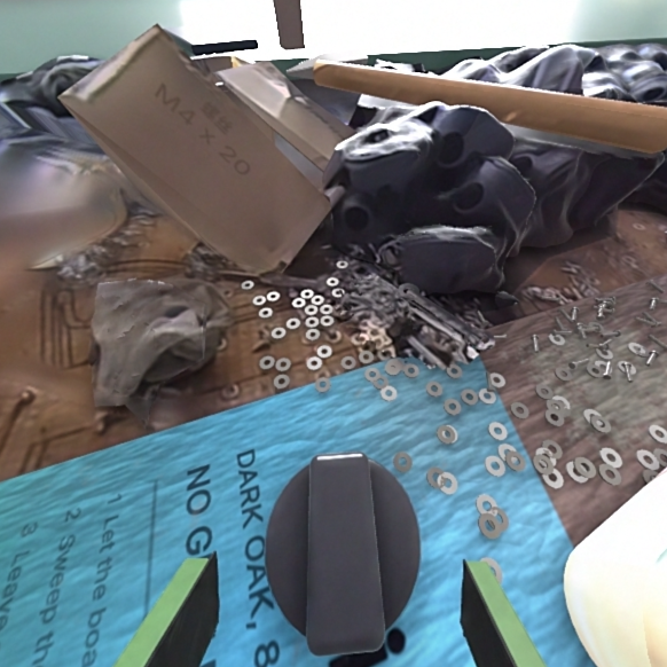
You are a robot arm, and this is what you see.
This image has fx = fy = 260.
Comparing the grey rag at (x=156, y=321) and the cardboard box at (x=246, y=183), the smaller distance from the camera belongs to the grey rag.
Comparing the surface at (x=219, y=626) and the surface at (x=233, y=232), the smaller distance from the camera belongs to the surface at (x=219, y=626).
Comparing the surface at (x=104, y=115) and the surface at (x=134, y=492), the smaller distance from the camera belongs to the surface at (x=134, y=492).
